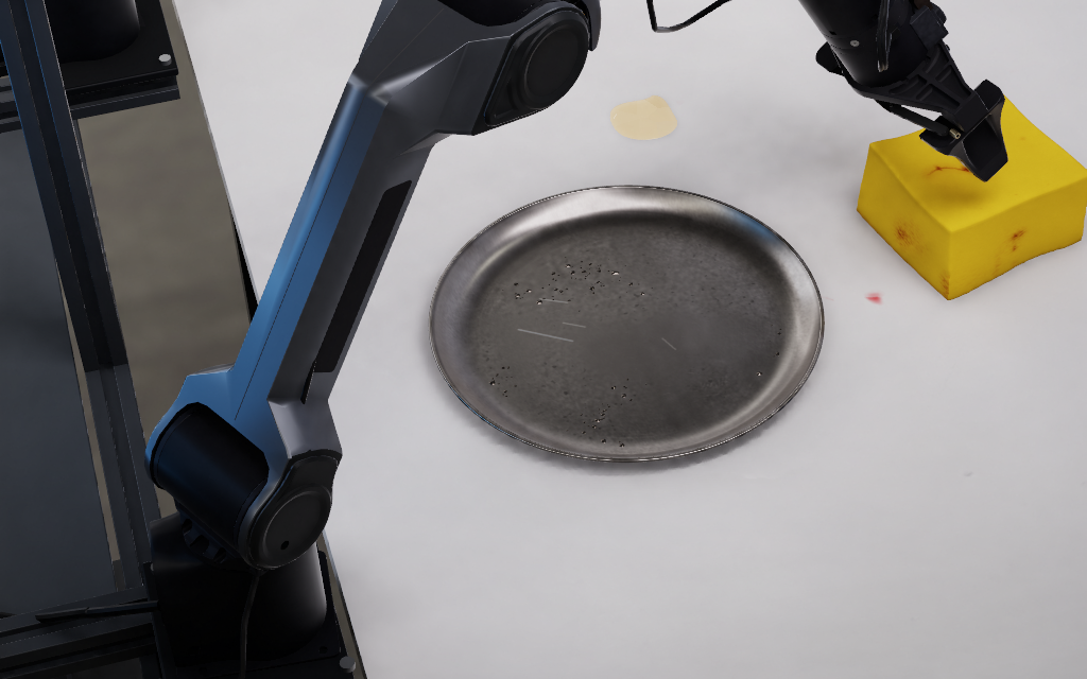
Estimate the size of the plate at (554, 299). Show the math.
Actual span ≈ 26.6 cm
Edge pixels: (428, 323), (824, 323)
Span in the image = 824 - 428 = 396 px
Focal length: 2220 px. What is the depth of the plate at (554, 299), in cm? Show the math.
Distance = focal length × actual span / span in the image = 2220 × 26.6 / 396 = 149.1 cm
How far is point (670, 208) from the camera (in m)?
1.58
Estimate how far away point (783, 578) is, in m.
1.34
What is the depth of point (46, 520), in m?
1.41
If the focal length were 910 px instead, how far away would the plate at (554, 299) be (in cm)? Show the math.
Distance = focal length × actual span / span in the image = 910 × 26.6 / 396 = 61.1 cm
